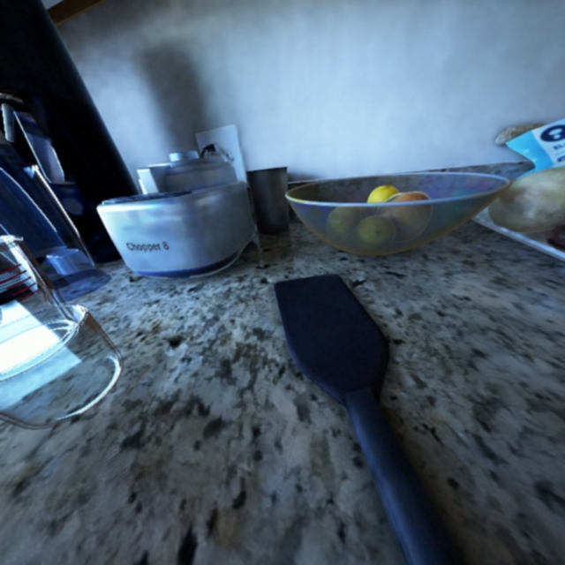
the clear tumbler located at 71,357/the dark cup located at 273,195 closer to camera ... The clear tumbler
sensor-to-clear glass fruit bowl located at 335,208 distance ... 21.3 cm
depth to point 191,538 ... 9.1 cm
the black spatula located at 342,350 depth (from camera) ... 16.3 cm
